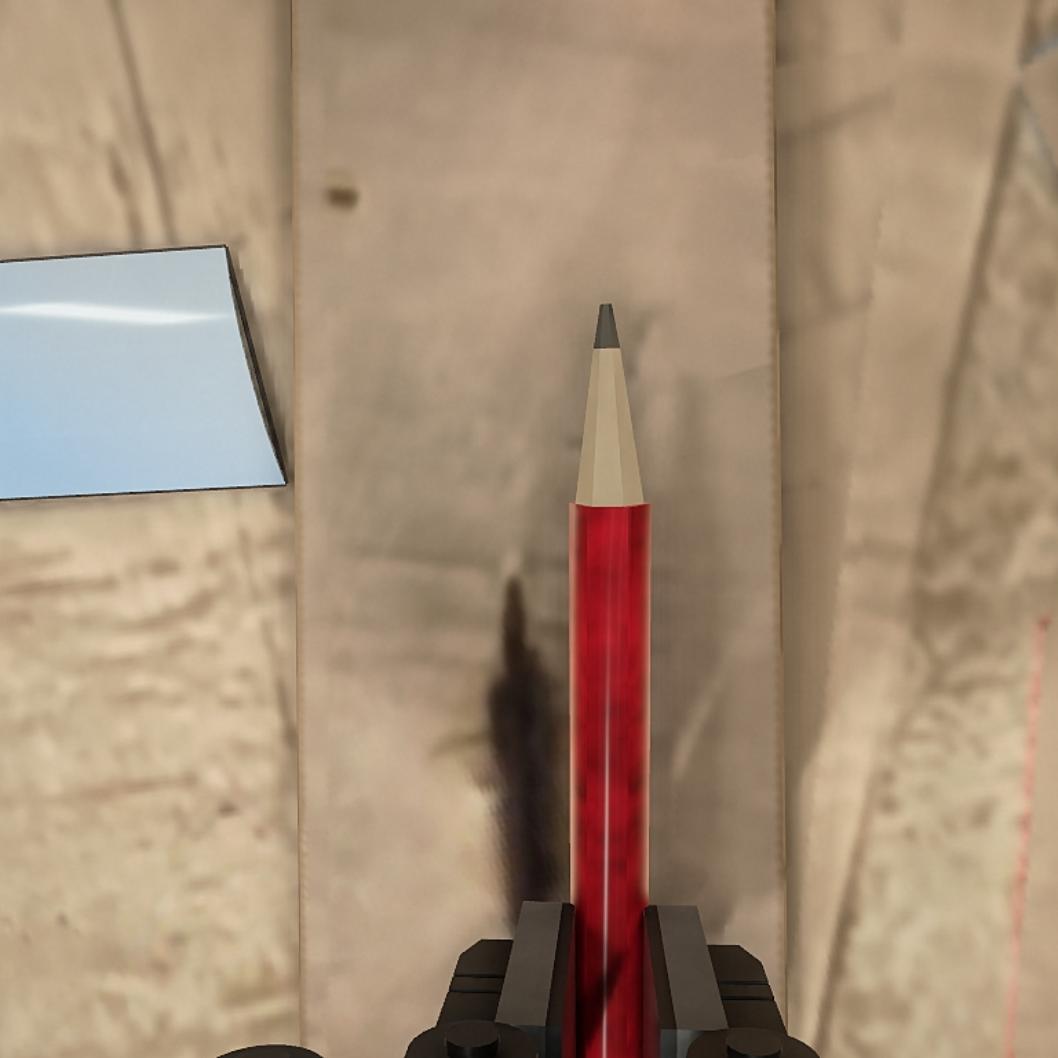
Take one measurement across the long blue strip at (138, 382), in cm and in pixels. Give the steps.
Physical span: about 3.7 cm
Edges: (132, 250), (144, 494)
Apparent span = sqrt((144 - 132)^2 + (494 - 250)^2) = 244 px
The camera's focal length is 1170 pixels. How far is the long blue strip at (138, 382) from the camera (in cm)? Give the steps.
Distance from the camera = focal length * physical span / apparent span = 1170 * 3.7 / 244 = 17.7 cm
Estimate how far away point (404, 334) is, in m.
0.16
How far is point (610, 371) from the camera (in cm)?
13.6
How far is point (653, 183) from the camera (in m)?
0.15
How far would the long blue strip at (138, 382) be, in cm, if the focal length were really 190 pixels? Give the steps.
Distance from the camera = focal length * physical span / apparent span = 190 * 3.7 / 244 = 2.9 cm
